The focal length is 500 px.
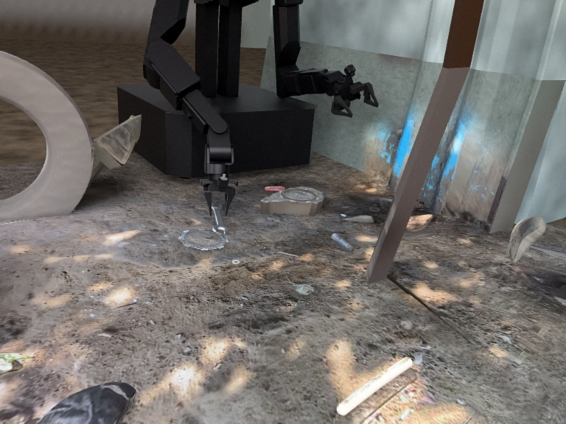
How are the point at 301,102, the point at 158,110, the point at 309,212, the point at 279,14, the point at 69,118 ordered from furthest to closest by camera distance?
the point at 301,102
the point at 279,14
the point at 158,110
the point at 309,212
the point at 69,118

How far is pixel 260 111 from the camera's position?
168.3 cm

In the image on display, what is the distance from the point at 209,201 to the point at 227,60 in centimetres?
70.6

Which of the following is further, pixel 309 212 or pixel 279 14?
pixel 279 14

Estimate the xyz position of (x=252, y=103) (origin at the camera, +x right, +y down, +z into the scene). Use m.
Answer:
(-0.111, -0.395, 1.811)

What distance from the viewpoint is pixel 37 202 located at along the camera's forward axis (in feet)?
4.16

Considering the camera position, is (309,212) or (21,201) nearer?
(21,201)

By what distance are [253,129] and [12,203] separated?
2.510ft

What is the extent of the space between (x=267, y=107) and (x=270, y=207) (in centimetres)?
45.4

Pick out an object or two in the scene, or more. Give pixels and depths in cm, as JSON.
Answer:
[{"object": "brown post", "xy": [456, 50], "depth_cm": 89.1}, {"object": "grey flat stone slab", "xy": [281, 205], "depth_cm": 148.5}, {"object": "pale stick", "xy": [366, 391], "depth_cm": 77.0}, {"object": "light grey ring", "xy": [66, 130], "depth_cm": 121.8}, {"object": "grey block", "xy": [112, 157], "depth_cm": 140.2}]

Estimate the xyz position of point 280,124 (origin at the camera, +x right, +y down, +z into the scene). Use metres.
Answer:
(-0.009, -0.306, 1.747)

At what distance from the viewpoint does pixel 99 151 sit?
1.37 meters

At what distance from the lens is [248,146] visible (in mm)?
1704

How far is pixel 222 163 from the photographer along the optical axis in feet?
4.45

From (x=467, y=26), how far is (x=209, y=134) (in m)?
0.72

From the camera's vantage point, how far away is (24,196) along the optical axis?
1288 millimetres

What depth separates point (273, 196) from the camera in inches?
59.22

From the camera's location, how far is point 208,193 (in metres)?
1.36
